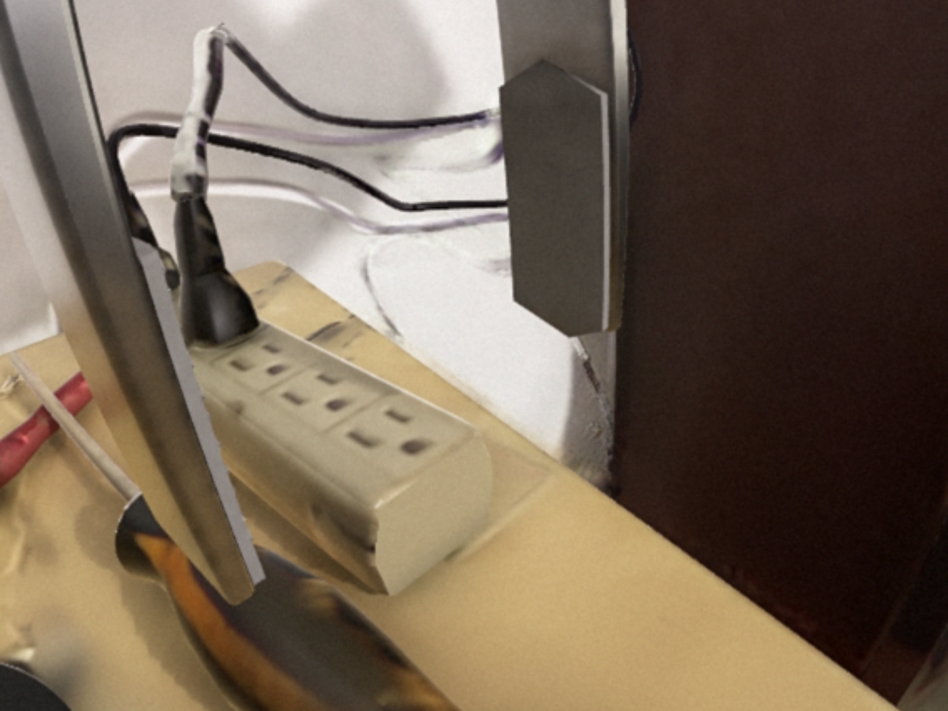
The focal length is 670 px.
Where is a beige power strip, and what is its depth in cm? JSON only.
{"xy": [284, 419], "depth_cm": 19.0}
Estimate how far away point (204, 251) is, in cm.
22.8
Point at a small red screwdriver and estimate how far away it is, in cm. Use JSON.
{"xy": [10, 449], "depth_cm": 23.1}
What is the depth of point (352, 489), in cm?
16.1
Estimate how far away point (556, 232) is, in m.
0.13
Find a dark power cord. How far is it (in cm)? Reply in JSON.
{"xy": [234, 44], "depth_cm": 27.9}
